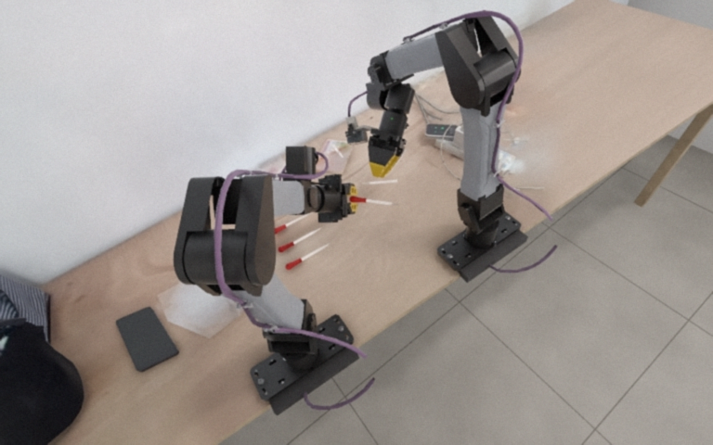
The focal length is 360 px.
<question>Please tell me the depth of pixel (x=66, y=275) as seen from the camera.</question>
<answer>The distance between the lens and pixel (x=66, y=275) is 91.5 cm.</answer>
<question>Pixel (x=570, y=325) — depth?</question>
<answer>Seen from the camera, pixel (x=570, y=325) lies at a depth of 142.8 cm.</answer>
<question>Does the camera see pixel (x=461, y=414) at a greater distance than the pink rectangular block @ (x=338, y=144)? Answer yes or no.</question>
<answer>Yes</answer>
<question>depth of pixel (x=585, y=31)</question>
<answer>Looking through the camera, pixel (x=585, y=31) is about 137.8 cm away.</answer>
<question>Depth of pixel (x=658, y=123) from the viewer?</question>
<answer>Pixel (x=658, y=123) is at a depth of 102.1 cm.</answer>
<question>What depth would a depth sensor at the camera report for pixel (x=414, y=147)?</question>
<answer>Relative to the camera, pixel (x=414, y=147) sits at a depth of 107.1 cm.</answer>
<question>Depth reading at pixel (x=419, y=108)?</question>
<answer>The distance between the lens and pixel (x=419, y=108) is 118.8 cm.</answer>
